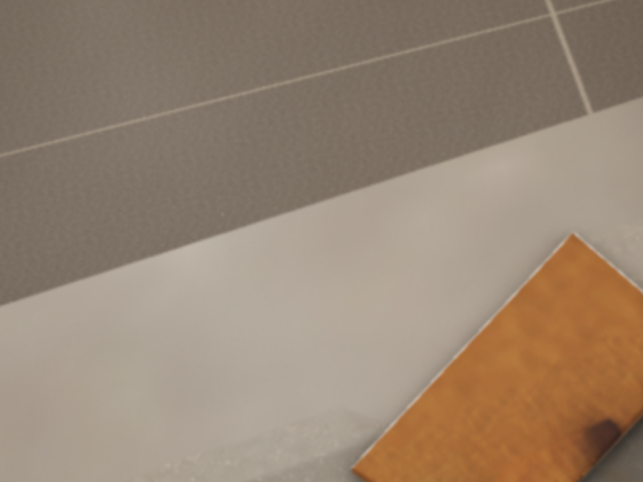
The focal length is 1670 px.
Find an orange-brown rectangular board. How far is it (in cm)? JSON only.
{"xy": [569, 317], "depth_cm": 167.7}
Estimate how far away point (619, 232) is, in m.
1.744
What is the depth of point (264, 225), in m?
1.796
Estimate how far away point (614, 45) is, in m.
1.872
